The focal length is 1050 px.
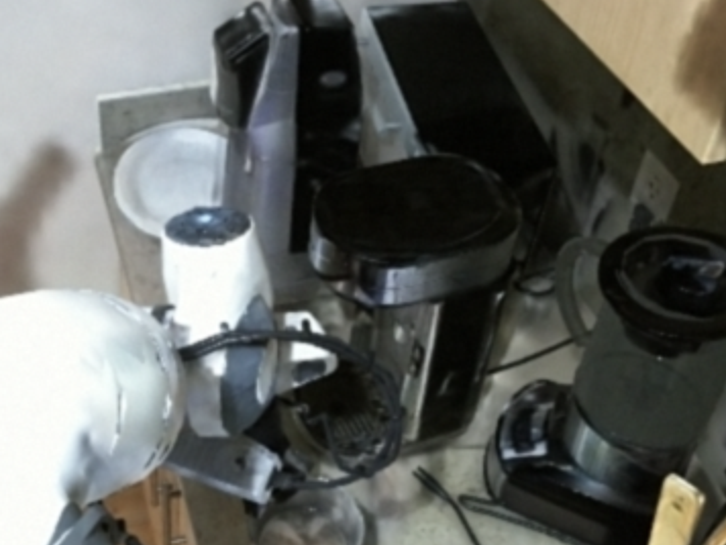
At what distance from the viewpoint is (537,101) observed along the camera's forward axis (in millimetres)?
1495

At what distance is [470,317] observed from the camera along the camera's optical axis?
1.140 m

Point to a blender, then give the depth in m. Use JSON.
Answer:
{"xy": [639, 394], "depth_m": 1.064}

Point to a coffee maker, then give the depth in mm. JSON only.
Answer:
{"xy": [410, 286], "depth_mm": 1062}

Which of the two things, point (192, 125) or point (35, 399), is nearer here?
point (35, 399)

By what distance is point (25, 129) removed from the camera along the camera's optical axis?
1.540m

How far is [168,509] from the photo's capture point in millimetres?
1442

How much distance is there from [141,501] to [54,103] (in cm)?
95.7

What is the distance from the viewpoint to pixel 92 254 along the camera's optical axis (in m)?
1.764

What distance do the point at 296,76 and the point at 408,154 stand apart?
0.224m

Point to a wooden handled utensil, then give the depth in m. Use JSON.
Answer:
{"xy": [673, 529], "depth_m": 0.812}

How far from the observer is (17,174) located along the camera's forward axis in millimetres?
1593

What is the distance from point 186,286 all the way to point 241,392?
0.090 meters

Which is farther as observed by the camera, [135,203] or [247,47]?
[135,203]

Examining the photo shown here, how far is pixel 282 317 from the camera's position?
945mm

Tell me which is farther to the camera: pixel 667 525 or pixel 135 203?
pixel 135 203

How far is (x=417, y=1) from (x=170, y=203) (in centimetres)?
50.1

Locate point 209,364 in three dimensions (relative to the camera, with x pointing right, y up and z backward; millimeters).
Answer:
(-111, -66, -754)

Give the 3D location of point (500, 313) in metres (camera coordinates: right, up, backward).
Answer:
(0.144, -0.042, -1.166)

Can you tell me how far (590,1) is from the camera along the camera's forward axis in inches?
32.39
